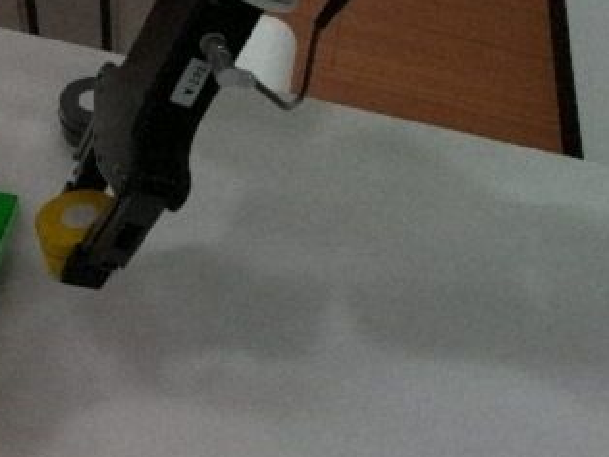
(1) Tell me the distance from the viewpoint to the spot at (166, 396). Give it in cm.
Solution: 38.9
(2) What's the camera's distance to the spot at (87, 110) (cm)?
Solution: 44.0
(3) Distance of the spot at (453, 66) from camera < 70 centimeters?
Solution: No.
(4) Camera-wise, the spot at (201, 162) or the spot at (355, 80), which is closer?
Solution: spot at (201, 162)
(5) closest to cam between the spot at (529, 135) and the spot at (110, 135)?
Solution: spot at (110, 135)
